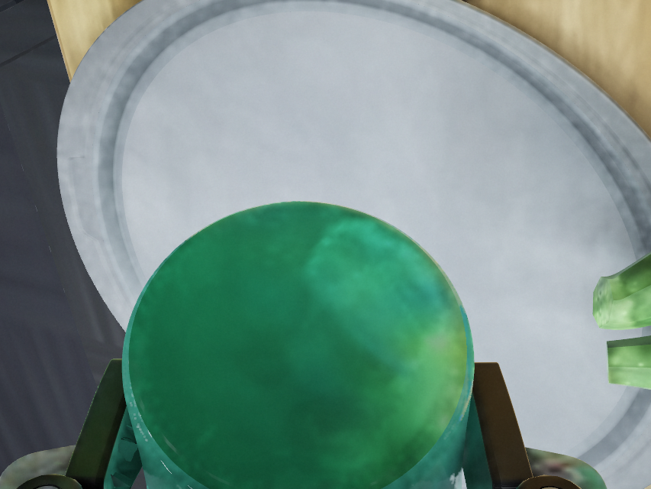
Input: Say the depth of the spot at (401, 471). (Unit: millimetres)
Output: 130
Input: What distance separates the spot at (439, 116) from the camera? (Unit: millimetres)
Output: 369
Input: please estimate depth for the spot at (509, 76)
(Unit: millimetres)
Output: 345
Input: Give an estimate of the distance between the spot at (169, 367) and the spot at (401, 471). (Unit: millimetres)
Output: 40
